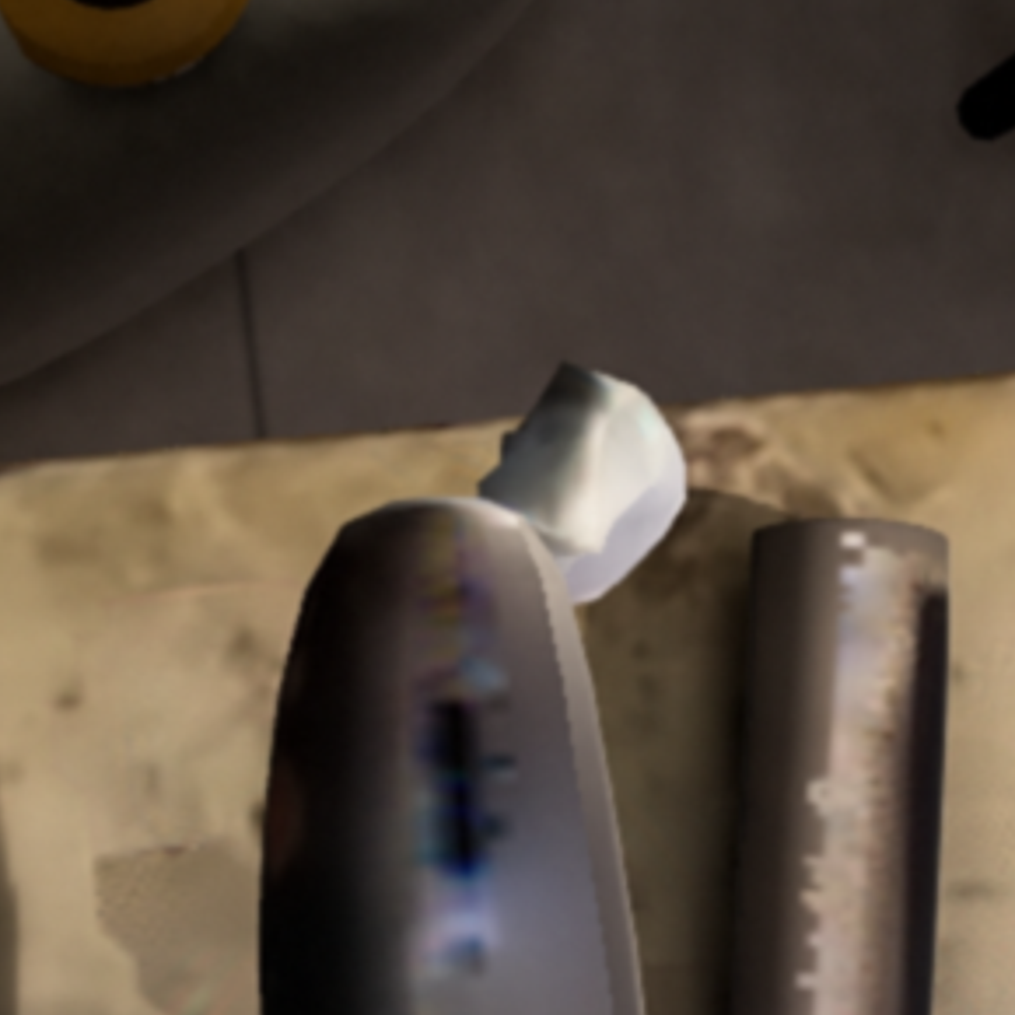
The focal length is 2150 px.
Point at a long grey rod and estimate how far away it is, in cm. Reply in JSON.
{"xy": [852, 628], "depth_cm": 19.0}
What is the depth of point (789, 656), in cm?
19.2
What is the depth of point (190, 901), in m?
0.202
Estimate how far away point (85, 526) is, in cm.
20.4
